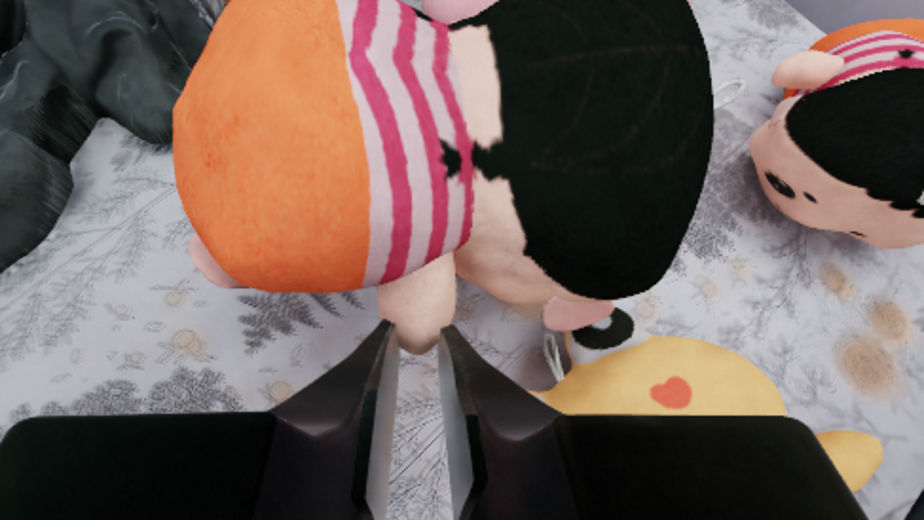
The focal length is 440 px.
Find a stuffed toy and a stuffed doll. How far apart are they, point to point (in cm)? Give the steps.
Stuffed toy: at (854, 101), depth ≈ 23.4 cm
Stuffed doll: at (558, 143), depth ≈ 12.1 cm
Gap across the image ≈ 20.4 cm
Depth gap = 23.4 - 12.1 = 11.3 cm
Total distance = √(gap across the image² + depth gap²) = √(20.4² + 11.3²) = 23.3 cm
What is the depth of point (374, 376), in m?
0.09
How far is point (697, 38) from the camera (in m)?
0.13
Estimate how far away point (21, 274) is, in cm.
23.8
